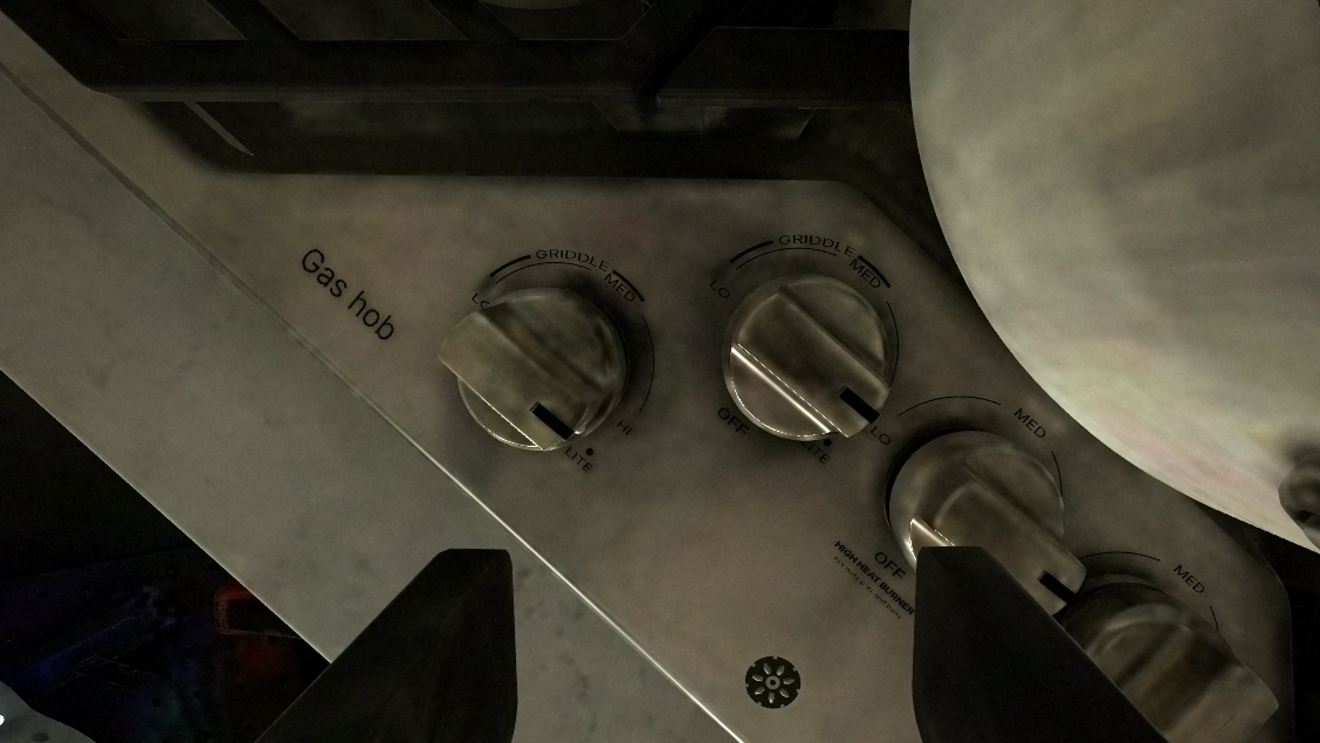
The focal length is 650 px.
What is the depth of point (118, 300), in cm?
20.1
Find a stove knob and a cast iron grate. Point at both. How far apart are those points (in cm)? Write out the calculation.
Stove knob: at (817, 330), depth ~ 14.6 cm
Cast iron grate: at (765, 66), depth ~ 15.0 cm
Offset in the image plane ~ 6.2 cm
Depth offset = 15.0 - 14.6 = 0.4 cm
Straight-line distance = sqrt(offset in the image plane**2 + depth offset**2) = sqrt(6.2**2 + 0.4**2) = 6.2 cm
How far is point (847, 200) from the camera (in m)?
0.182
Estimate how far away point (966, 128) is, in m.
0.102
